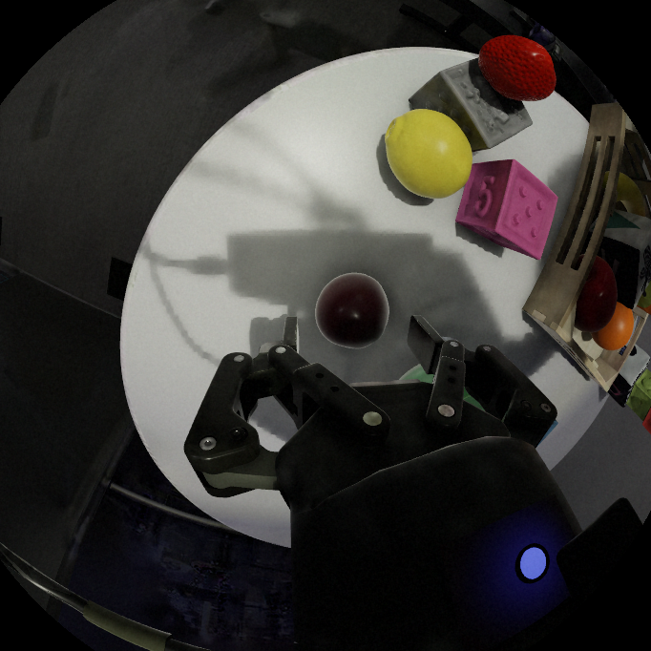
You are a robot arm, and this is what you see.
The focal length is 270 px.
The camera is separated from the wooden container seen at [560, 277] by 18 cm.
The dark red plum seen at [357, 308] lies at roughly 16 cm from the camera.
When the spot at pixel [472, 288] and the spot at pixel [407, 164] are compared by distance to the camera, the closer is the spot at pixel [407, 164].
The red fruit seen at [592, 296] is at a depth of 15 cm.
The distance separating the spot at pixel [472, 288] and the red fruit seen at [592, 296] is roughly 12 cm.
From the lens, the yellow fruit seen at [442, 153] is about 11 cm away.
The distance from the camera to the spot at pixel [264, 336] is 21 cm.
